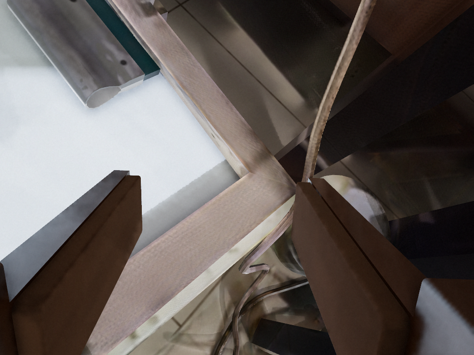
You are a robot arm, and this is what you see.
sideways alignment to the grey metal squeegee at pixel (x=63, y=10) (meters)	left 0.140
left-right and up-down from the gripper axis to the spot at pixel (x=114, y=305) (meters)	left 0.072, down 0.121
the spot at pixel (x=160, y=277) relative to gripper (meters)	left 0.044, down 0.111, forward 0.129
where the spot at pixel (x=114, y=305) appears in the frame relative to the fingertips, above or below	below
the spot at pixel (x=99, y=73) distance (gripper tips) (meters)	0.235
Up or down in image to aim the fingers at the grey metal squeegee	up
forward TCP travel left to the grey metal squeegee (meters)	0.245
